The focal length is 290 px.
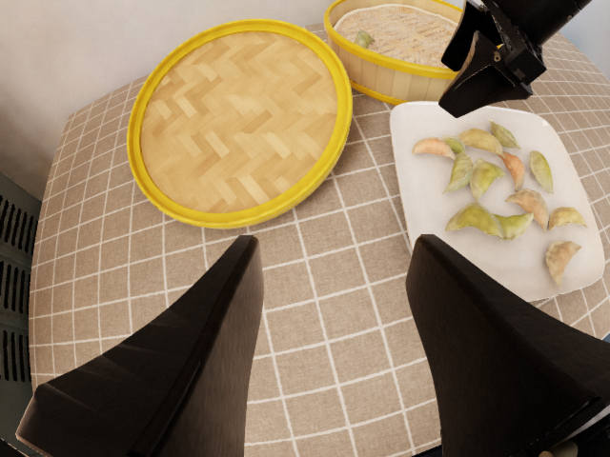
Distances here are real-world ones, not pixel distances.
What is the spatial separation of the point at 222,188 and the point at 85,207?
231 mm

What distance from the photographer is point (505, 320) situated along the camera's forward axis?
4.4cm

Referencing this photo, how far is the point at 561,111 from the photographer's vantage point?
0.326 m

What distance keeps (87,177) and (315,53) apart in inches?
14.55

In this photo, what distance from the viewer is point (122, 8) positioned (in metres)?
0.312

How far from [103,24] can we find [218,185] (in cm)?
39.2

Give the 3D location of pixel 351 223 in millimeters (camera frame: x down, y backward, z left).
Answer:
(-5, -282, -45)

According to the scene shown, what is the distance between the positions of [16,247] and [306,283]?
462mm

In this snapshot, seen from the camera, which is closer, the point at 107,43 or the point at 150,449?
the point at 150,449

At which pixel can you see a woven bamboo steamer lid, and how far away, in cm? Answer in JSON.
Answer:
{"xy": [265, 86], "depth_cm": 29.7}

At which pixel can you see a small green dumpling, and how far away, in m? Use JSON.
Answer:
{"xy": [461, 177], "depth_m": 0.256}

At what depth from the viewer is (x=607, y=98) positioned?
13.42 inches

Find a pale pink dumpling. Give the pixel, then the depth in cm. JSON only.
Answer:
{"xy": [445, 149], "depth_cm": 27.1}

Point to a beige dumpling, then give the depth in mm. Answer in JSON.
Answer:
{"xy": [557, 266], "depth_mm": 210}

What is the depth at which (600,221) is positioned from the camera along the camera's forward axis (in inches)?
9.72

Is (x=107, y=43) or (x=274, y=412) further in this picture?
(x=107, y=43)

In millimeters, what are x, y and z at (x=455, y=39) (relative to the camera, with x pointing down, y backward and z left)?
(-178, -209, -141)

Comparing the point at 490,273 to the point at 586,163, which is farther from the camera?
the point at 586,163

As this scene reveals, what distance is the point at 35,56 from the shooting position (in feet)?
0.978

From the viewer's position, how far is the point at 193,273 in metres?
0.276

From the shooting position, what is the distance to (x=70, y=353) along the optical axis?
247 millimetres
